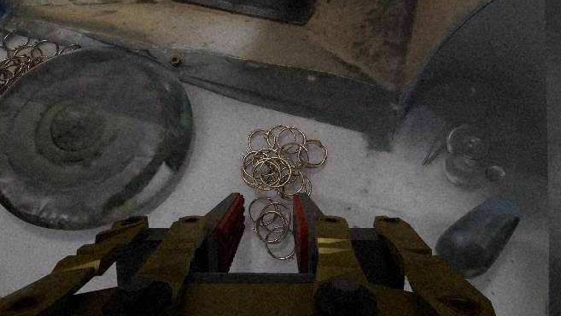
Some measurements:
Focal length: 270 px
**Question:** Under 29 centimetres from the camera, the surface at (494, 258)? Write 1 for yes and 0 for no.
**Answer:** 1

**Question:** What is the depth value of the grey tapered block at (472, 259) in centimeters? Tell me briefly.
**Answer:** Roughly 13.3 centimetres from the viewpoint.

**Question:** Find the depth of the metal ring at (289, 166). I need it in centimeters. Tell me briefly.
**Answer:** 16.0 centimetres or so.

**Question:** Camera distance of the small translucent discs at (461, 167) in centimeters? Tell me briefly.
**Answer:** Looks like 17.0 centimetres.

**Question:** The surface at (185, 142) or the surface at (294, 32), which one's closer? Answer in a sentence.
**Answer:** The surface at (185, 142) is closer to the camera.

**Question:** I'd like the distance from the camera to the surface at (16, 202). I need it in centimeters. Answer in a sentence.
**Answer:** It's about 15.1 centimetres away.

**Question:** The surface at (59, 219) or the surface at (190, 250), farther from camera? Answer in a sentence.
**Answer:** The surface at (59, 219) lies farther out.

**Question:** Check whether the distance from the camera to the surface at (274, 143) exceeds 7 centimetres. Write 1 for yes and 0 for no.
**Answer:** 1

